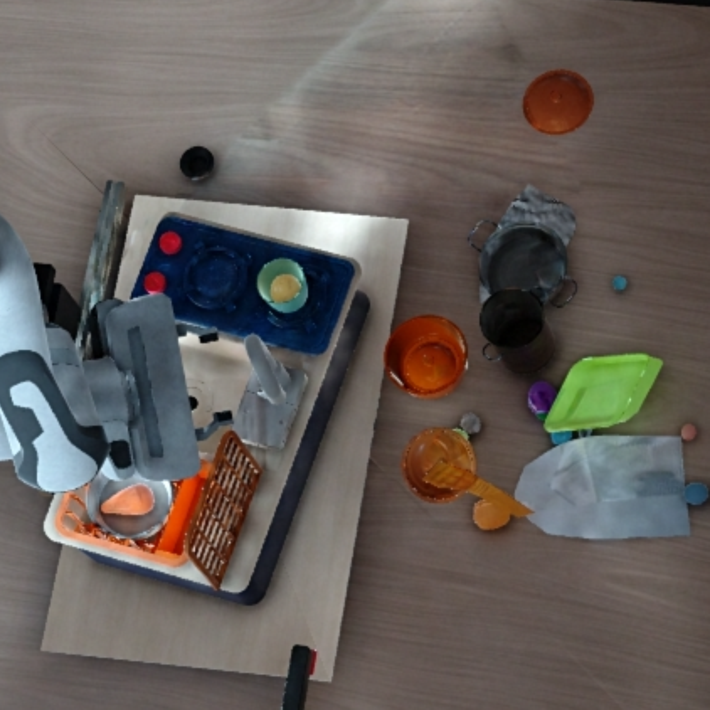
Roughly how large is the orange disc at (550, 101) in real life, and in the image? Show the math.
Real size ≈ 8.0 cm
Edge pixels: (523, 101), (593, 101)
Size in the image = 593 − 523 = 70 px
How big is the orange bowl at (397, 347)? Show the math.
Real size ≈ 9.5 cm
Edge pixels: (383, 356), (467, 356)
Size in the image = 467 − 383 = 84 px
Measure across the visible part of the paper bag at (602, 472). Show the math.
Real size ≈ 11.4 cm
Edge pixels: (602, 436), (602, 538)
Size in the image = 538 − 436 = 102 px
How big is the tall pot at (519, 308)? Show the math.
Real size ≈ 10.1 cm
Edge pixels: (511, 287), (522, 373)
Size in the image = √((522 − 511)² + (373 − 287)²) = 87 px
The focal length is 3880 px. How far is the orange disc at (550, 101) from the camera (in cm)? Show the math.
Distance from the camera = focal length × real size ÷ size in the image = 3880 × 8.0 ÷ 70 = 443.4 cm
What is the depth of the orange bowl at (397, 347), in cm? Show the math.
Distance from the camera = focal length × real size ÷ size in the image = 3880 × 9.5 ÷ 84 = 438.8 cm
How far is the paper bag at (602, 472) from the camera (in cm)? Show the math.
Distance from the camera = focal length × real size ÷ size in the image = 3880 × 11.4 ÷ 102 = 433.6 cm
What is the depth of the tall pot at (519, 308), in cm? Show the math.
Distance from the camera = focal length × real size ÷ size in the image = 3880 × 10.1 ÷ 87 = 450.4 cm
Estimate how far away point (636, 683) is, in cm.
412.8
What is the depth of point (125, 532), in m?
4.251
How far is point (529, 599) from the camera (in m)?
4.193
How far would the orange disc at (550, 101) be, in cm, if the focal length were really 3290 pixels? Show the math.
Distance from the camera = focal length × real size ÷ size in the image = 3290 × 8.0 ÷ 70 = 376.0 cm
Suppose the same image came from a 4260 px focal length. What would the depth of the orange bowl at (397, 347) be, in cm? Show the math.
Distance from the camera = focal length × real size ÷ size in the image = 4260 × 9.5 ÷ 84 = 481.8 cm
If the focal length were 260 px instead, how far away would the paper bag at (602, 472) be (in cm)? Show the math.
Distance from the camera = focal length × real size ÷ size in the image = 260 × 11.4 ÷ 102 = 29.1 cm
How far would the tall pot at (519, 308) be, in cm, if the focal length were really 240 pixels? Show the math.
Distance from the camera = focal length × real size ÷ size in the image = 240 × 10.1 ÷ 87 = 27.9 cm
